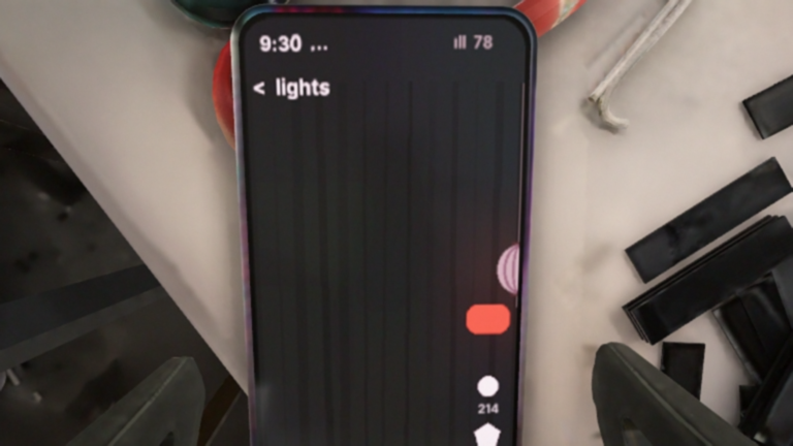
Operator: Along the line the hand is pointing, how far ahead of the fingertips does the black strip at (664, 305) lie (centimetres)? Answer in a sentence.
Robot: Along where the gripper points, the separation between its tips and the black strip at (664, 305) is 1.9 centimetres.
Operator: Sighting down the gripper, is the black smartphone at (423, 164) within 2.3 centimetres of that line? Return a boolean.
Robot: false
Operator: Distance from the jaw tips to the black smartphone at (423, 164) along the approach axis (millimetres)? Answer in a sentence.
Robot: The remaining forward travel before the fingers are even with the black smartphone at (423, 164) is 29 millimetres.
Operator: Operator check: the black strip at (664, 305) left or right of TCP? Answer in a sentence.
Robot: The lateral correction needed for the black strip at (664, 305) is to the right.
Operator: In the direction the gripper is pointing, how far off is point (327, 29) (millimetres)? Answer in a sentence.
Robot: Along the gripper's pointing direction, point (327, 29) lies ahead of the fingertips by 43 millimetres.
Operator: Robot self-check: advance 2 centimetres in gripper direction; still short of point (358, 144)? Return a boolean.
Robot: true
